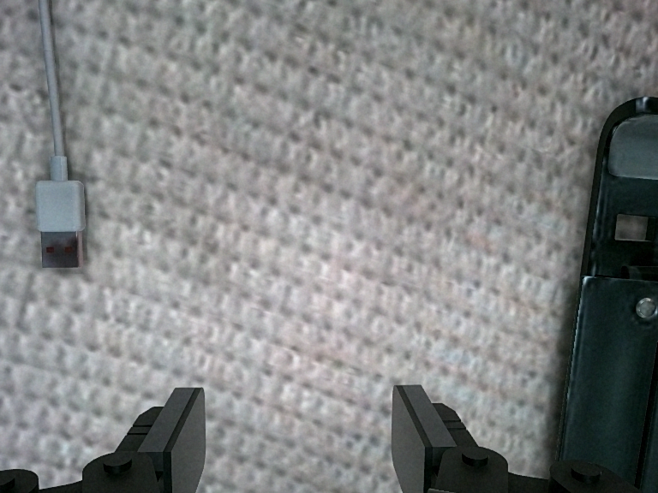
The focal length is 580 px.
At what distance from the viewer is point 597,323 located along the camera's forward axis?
198mm

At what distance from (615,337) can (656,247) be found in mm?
35

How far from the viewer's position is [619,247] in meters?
0.202

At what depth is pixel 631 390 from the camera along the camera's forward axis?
202 mm

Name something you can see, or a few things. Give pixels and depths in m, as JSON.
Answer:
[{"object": "grey usb cable", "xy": [50, 56], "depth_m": 0.188}, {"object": "usb plug", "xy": [56, 240], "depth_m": 0.193}]

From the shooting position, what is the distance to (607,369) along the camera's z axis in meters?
0.200

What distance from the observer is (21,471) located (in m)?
0.104

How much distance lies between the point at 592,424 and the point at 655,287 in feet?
0.171

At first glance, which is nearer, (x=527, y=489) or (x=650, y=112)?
(x=527, y=489)

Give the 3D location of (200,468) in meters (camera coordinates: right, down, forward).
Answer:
(-0.032, 0.056, 0.146)

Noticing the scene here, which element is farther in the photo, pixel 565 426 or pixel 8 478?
pixel 565 426

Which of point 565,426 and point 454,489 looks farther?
point 565,426

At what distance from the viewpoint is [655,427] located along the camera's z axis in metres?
0.204

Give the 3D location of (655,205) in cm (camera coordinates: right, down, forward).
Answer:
(11.2, -1.4, 20.1)

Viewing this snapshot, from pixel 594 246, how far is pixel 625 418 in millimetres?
61

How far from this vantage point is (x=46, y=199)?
19.1 cm

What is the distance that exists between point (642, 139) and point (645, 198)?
21 mm

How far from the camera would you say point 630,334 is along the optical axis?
0.199 meters
